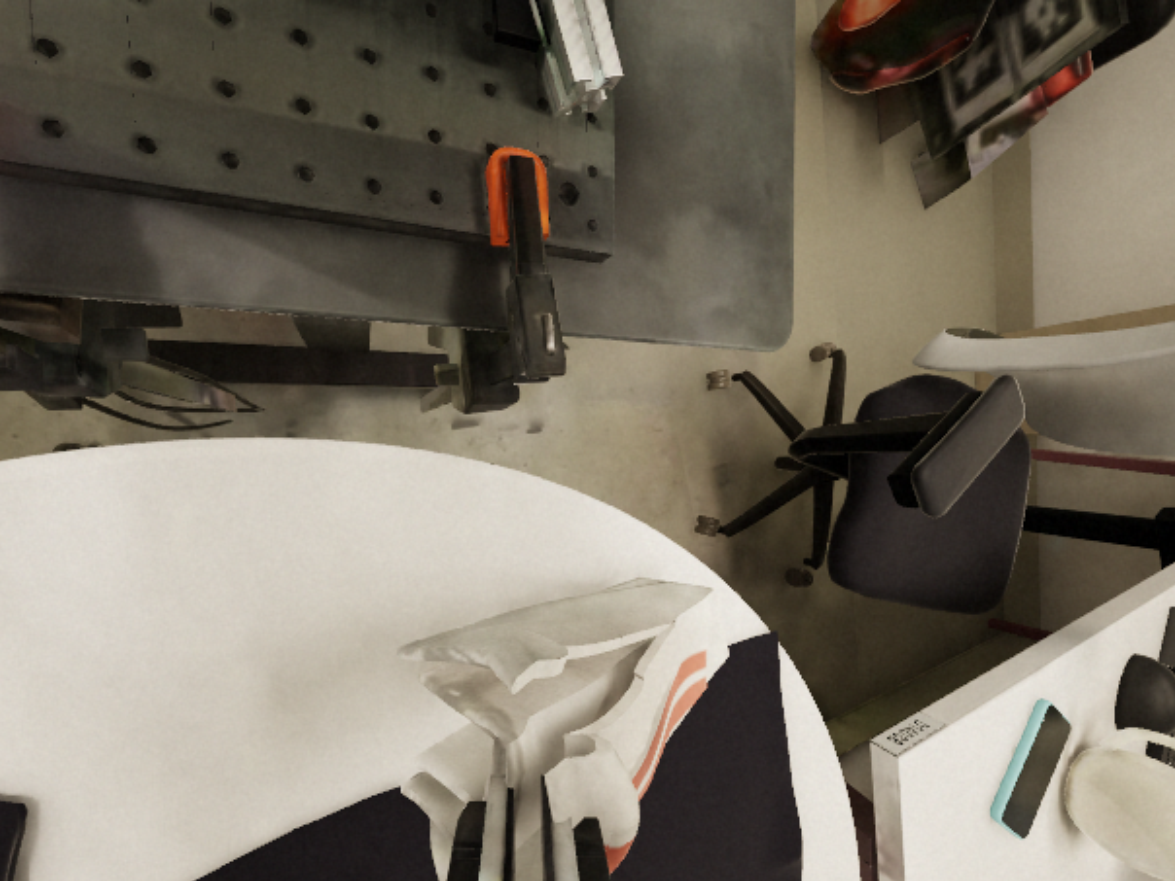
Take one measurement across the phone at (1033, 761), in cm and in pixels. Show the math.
Actual size ≈ 14.1 cm
Edge pixels: (1005, 829), (1056, 707)
Apparent size = √((1056 − 1005)² + (829 − 707)²) = 132 px
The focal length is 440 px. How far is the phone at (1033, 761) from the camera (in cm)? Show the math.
Distance = focal length × actual size / apparent size = 440 × 14.1 / 132 = 47.0 cm
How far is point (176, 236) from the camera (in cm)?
16.9
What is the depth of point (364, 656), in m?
0.23
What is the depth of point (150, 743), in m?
0.20
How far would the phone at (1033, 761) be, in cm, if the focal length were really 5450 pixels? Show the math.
Distance = focal length × actual size / apparent size = 5450 × 14.1 / 132 = 582.2 cm
